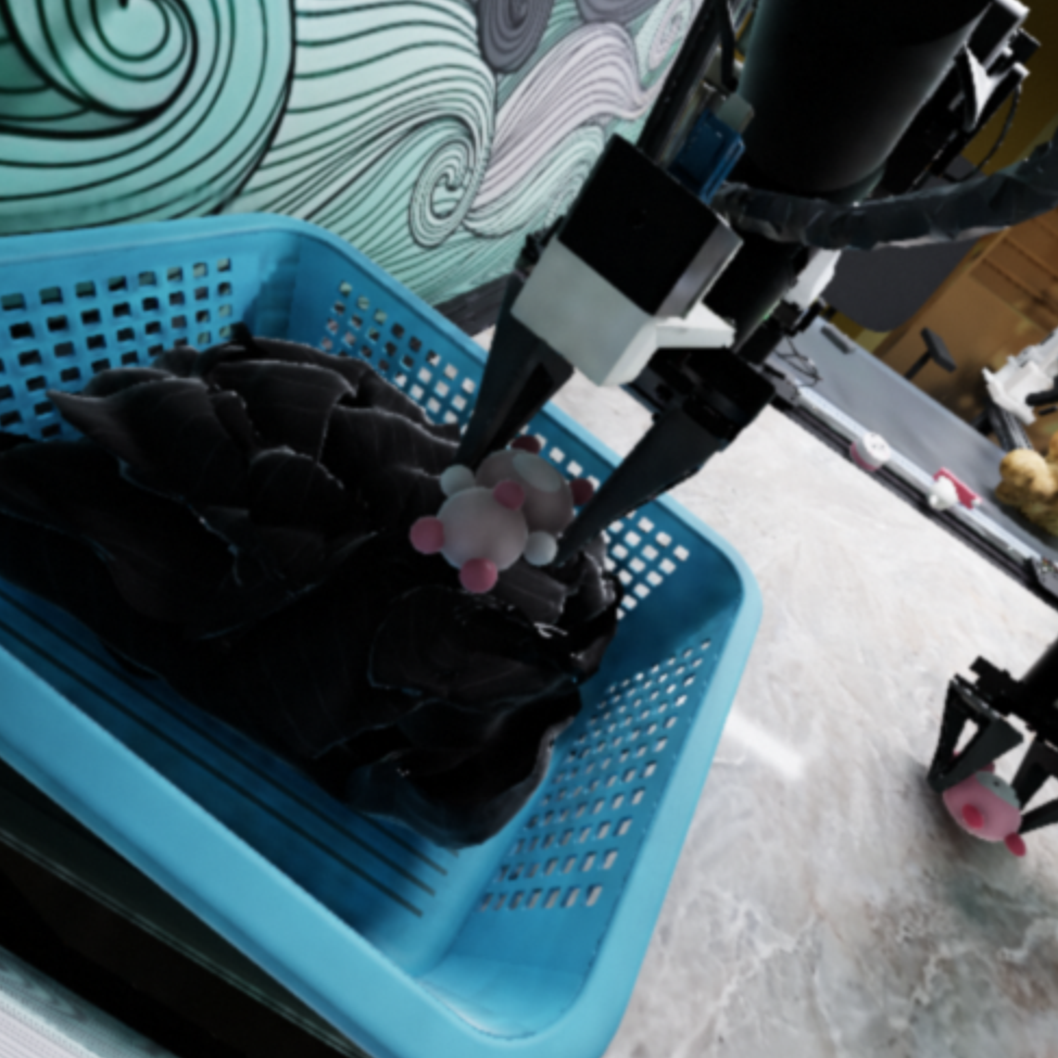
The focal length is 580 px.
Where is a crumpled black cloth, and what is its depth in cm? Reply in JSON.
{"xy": [242, 498], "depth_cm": 22.4}
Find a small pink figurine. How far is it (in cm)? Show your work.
Location: (1000, 815)
Opposite edges: (968, 833), (1018, 800)
Apparent size = sqrt((1018 - 968)^2 + (833 - 800)^2) = 60 px
Physical size ≈ 4.2 cm
Depth = focal length * physical size / apparent size = 580 * 4.2 / 60 = 40.6 cm
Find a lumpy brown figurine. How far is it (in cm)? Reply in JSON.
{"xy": [1054, 494], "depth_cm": 89.8}
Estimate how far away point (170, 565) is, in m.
0.214
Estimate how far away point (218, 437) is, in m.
0.222
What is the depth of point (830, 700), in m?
0.457
